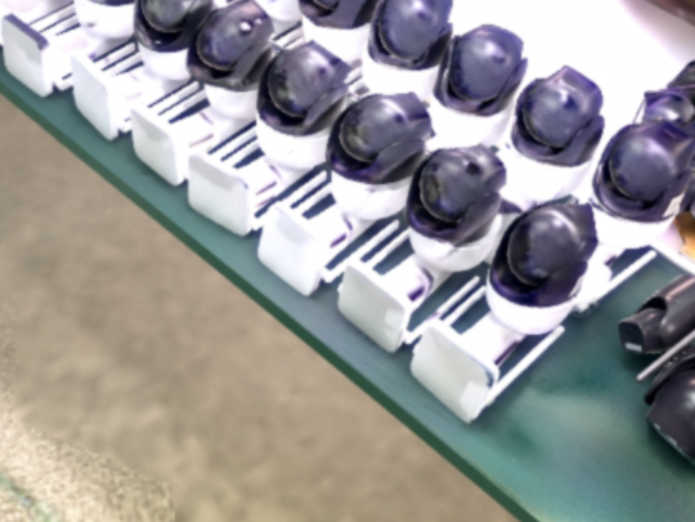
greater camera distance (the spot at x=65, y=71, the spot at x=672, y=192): the spot at x=65, y=71
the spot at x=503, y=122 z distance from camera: 1.122 metres
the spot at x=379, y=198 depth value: 1.026 metres
